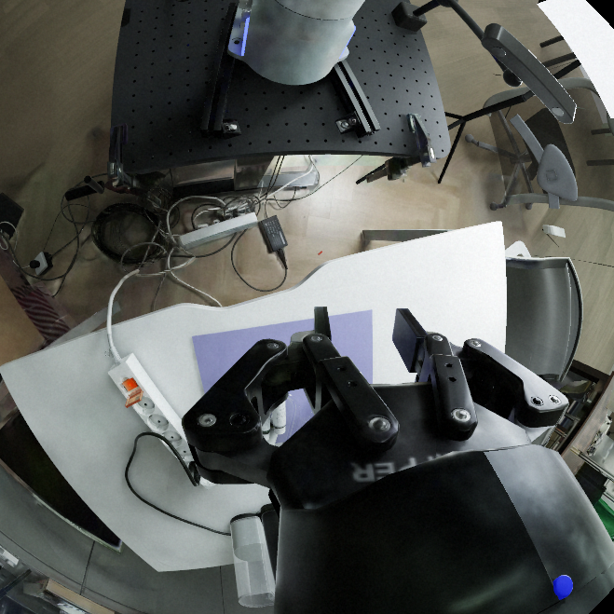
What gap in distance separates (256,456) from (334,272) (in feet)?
1.47

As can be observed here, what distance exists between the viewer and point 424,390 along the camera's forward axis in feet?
0.31

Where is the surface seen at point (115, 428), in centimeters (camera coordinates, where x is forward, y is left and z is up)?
(46.4, 37.9, -24.3)

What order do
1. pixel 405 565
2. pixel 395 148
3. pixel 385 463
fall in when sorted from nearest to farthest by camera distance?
pixel 405 565 → pixel 385 463 → pixel 395 148

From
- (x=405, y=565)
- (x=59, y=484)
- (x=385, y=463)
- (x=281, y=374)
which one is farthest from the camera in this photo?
(x=59, y=484)

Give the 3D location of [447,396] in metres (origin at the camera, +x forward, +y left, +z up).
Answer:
(0.081, -0.044, -0.028)

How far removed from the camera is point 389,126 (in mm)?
433

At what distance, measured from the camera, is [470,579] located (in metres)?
0.02

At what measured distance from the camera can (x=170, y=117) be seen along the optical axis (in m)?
0.35

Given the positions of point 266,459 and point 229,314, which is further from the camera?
point 229,314

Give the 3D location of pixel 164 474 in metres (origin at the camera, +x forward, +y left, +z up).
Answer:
(0.514, 0.307, -0.367)

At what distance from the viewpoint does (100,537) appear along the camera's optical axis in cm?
81.0

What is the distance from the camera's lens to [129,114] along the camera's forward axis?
32.5cm

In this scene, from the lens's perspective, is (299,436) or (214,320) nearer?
(299,436)

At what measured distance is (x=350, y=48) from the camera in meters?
0.38

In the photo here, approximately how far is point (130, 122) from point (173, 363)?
0.41 metres

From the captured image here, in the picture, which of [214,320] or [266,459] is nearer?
[266,459]

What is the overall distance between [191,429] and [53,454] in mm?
724

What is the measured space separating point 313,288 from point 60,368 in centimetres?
51.0

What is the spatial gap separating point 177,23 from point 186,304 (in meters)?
0.51

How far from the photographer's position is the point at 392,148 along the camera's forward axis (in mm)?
442

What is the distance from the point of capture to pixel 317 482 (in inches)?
2.44

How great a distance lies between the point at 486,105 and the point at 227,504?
70.74 inches
